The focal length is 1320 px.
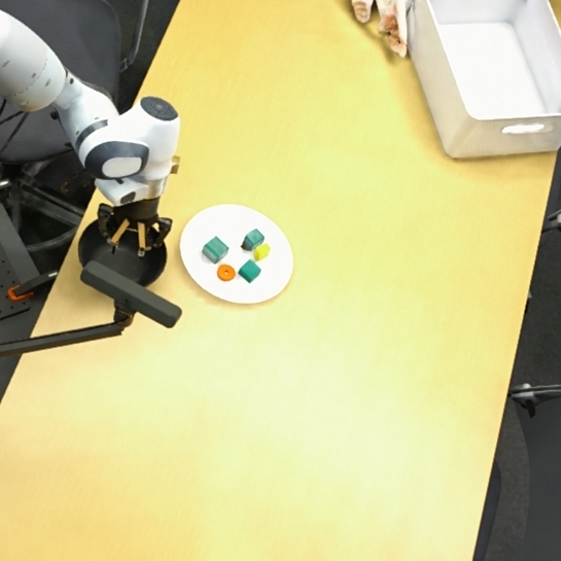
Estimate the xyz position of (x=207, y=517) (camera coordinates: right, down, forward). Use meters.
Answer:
(-0.131, 0.423, 2.355)

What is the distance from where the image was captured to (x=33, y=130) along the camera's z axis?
2.910 metres

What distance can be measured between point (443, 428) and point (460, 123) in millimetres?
669

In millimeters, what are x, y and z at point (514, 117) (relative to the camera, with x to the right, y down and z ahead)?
(490, -341, 2779)

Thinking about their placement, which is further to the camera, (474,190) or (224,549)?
(474,190)

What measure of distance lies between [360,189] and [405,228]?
0.125m

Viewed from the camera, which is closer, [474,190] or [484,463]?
[484,463]

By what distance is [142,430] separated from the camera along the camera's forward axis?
2.410 m

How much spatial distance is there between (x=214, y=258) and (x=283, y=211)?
8.14 inches

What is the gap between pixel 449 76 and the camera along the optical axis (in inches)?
111.35

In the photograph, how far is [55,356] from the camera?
2.445m

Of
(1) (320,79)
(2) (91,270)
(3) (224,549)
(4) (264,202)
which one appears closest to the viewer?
(2) (91,270)

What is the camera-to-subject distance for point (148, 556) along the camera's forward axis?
2294 millimetres

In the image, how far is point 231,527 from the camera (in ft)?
7.726

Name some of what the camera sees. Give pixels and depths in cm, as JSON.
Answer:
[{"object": "white plate", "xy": [273, 274], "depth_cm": 263.6}, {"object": "green block", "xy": [216, 249], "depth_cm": 260.6}, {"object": "bin", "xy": [462, 62], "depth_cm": 304.1}]

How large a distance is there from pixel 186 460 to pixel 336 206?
0.668 metres

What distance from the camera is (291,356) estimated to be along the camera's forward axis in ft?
8.391

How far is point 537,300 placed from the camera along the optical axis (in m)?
4.005
